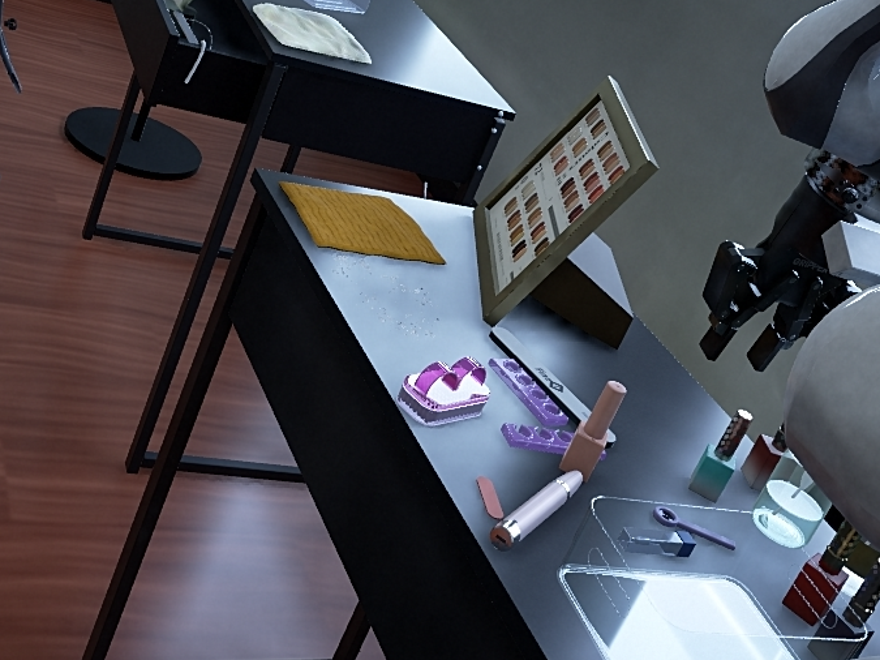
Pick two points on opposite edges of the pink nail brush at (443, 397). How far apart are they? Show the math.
True size ≈ 5.2 cm
Edges: (436, 362), (449, 422)
Size in the image = √((449 - 436)² + (422 - 362)²) = 61 px
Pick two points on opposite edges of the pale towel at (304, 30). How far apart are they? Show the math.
True size ≈ 15.9 cm
Edges: (259, 19), (359, 44)
Size in the image = √((359 - 259)² + (44 - 19)²) = 103 px
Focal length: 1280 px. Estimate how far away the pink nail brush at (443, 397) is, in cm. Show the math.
Depth = focal length × true size / size in the image = 1280 × 5.2 / 61 = 109.1 cm
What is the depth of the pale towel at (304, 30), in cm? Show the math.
Depth = focal length × true size / size in the image = 1280 × 15.9 / 103 = 197.6 cm
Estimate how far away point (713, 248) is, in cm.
263.6
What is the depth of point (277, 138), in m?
1.849
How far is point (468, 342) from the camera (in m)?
1.204
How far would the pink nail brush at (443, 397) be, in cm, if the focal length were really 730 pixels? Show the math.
Depth = focal length × true size / size in the image = 730 × 5.2 / 61 = 62.2 cm
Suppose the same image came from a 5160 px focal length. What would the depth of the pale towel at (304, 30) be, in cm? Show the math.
Depth = focal length × true size / size in the image = 5160 × 15.9 / 103 = 796.5 cm
